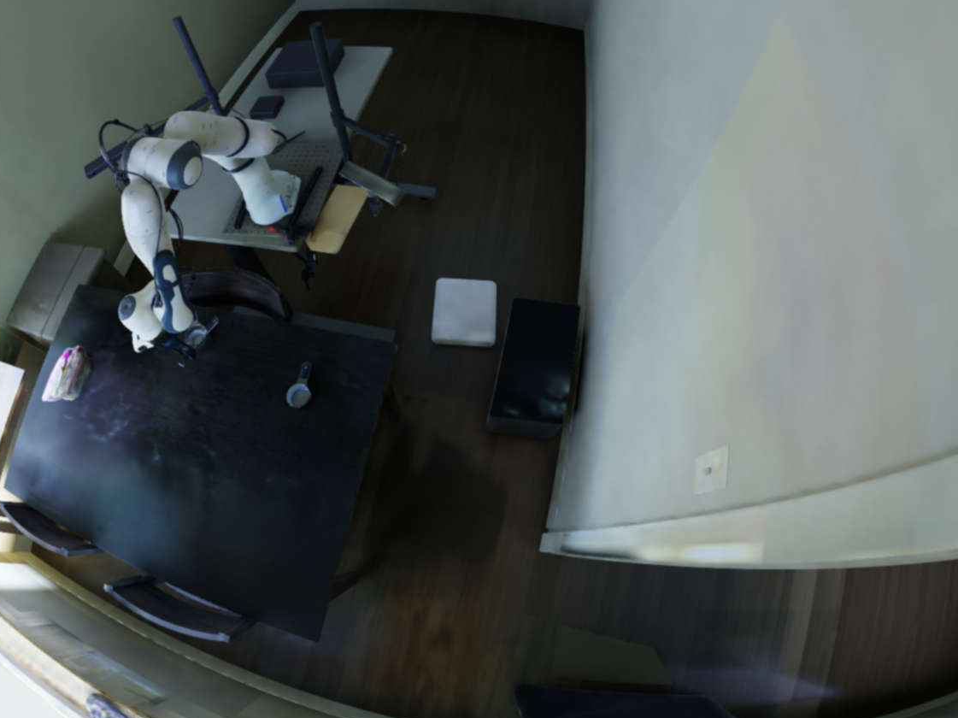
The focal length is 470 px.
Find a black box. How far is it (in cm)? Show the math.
Pixel: (535, 355)
Edge pixels: (523, 435), (545, 301)
Size in pixels = √((545 - 523)² + (435 - 301)²) = 136 px
Actual size ≈ 58.4 cm
Depth = focal length × actual size / size in pixels = 470 × 58.4 / 136 = 201.8 cm
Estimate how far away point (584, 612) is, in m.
1.76
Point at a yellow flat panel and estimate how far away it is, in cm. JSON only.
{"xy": [340, 209], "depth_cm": 149.2}
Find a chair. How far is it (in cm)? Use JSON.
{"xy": [129, 594], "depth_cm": 112.2}
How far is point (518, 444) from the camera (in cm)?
204.5
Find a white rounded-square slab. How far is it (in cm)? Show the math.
Pixel: (454, 324)
Edge pixels: (433, 310), (495, 314)
Size in pixels = √((495 - 433)² + (314 - 310)²) = 62 px
Actual size ≈ 29.7 cm
Depth = focal length × actual size / size in pixels = 470 × 29.7 / 62 = 225.1 cm
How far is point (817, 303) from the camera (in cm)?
45.4
